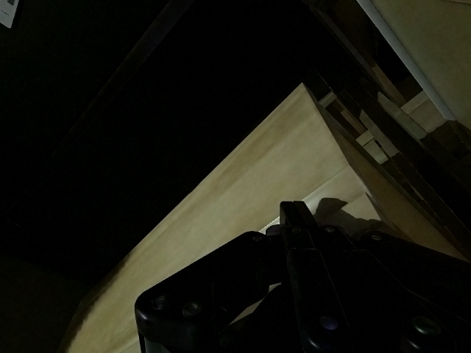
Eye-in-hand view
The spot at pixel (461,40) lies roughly 14.1 cm from the fingertips.
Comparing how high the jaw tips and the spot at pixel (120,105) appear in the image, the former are lower.
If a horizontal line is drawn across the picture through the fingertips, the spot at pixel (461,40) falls above it.
